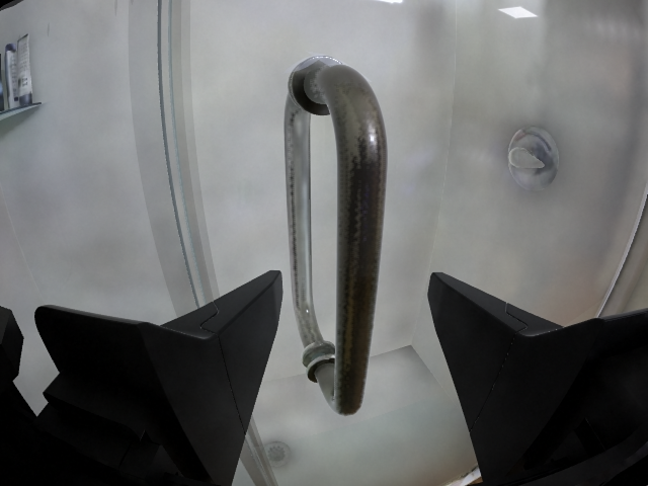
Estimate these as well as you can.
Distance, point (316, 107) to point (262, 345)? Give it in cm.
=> 11.3 centimeters.
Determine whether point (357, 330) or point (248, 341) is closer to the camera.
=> Point (248, 341).
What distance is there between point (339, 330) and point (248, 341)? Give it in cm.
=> 7.4 centimeters.
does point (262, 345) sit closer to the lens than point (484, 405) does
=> No.
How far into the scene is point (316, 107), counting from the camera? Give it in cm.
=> 14.2 centimeters.
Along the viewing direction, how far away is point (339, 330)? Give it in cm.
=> 14.1 centimeters.
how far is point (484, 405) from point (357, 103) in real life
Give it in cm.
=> 10.1 centimeters.
